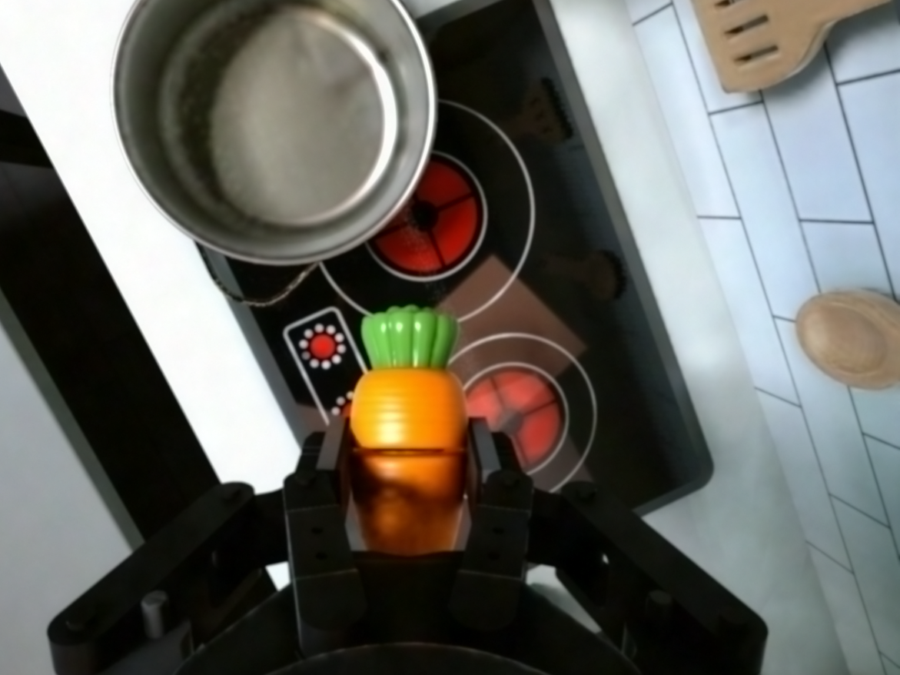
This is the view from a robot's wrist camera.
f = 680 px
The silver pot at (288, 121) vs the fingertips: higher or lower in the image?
Higher.
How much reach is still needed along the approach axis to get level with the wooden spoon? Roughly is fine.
~3 cm.
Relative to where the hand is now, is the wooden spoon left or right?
Right.
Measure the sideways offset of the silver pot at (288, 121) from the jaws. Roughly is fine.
Left 5 cm.
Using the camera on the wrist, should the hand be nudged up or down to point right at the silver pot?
Up.
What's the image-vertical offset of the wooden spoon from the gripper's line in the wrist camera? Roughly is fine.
Up 3 cm.
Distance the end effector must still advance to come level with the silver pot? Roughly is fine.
~12 cm.
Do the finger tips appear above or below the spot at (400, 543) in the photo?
Above.
